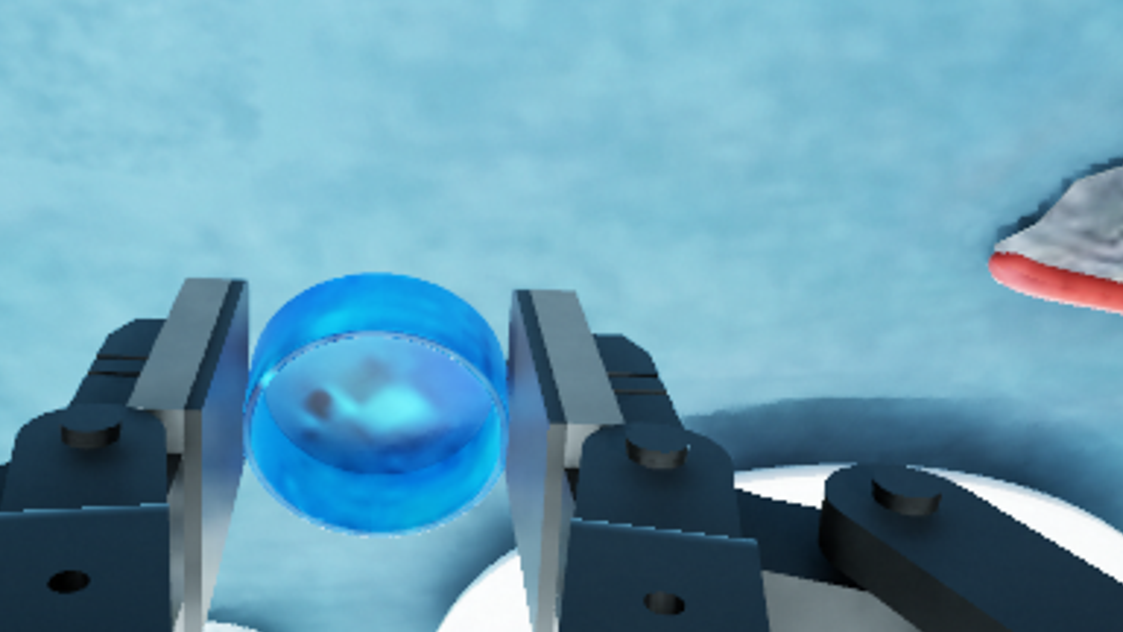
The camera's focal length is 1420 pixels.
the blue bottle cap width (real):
2.9 cm
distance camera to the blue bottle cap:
16.9 cm
